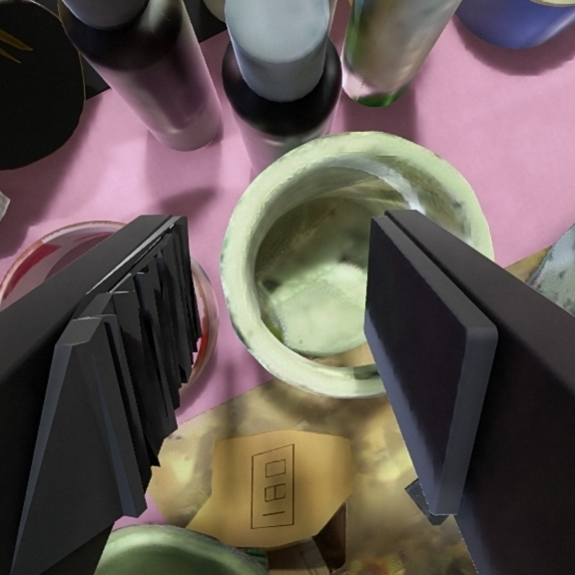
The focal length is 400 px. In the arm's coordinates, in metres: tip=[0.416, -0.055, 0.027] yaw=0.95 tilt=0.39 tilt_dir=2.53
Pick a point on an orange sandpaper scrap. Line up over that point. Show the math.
Orange sandpaper scrap: pixel (291, 473)
Going straight down, the gripper lands at: (283, 276)
Gap right in the picture ≈ 0.001 m
Gap up in the picture ≈ -0.086 m
Picture right, in the arm's axes = (cos(yaw), sin(yaw)) = (cos(0.95), sin(0.95)) = (0.582, 0.813)
Picture up, in the arm's axes = (-sin(yaw), cos(yaw)) = (-0.813, 0.582)
Move = gap right × picture right + gap up × picture up = 0.001 × (0.582, 0.813) + (-0.086) × (-0.813, 0.582) = (0.070, -0.049) m
Goal = tip + move = (0.416, -0.055) + (0.070, -0.049) = (0.486, -0.104) m
Length of the move = √(0.070² + (-0.049)²) = 0.085 m
Lined up before moving (within 0.02 m)? 0.085 ≥ 0.02, so no
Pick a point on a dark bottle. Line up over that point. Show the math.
Dark bottle: pixel (139, 42)
Going straight down, the gripper lands at: (283, 276)
Gap right in the picture ≈ -0.035 m
Gap up in the picture ≈ 0.061 m
Picture right, in the arm's axes = (cos(yaw), sin(yaw)) = (cos(0.95), sin(0.95)) = (0.582, 0.813)
Picture up, in the arm's axes = (-sin(yaw), cos(yaw)) = (-0.813, 0.582)
Move = gap right × picture right + gap up × picture up = -0.035 × (0.582, 0.813) + 0.061 × (-0.813, 0.582) = (-0.070, 0.007) m
Goal = tip + move = (0.416, -0.055) + (-0.070, 0.007) = (0.346, -0.048) m
Length of the move = √((-0.070)² + 0.007²) = 0.070 m
Lined up before moving (within 0.02 m)? 0.070 ≥ 0.02, so no
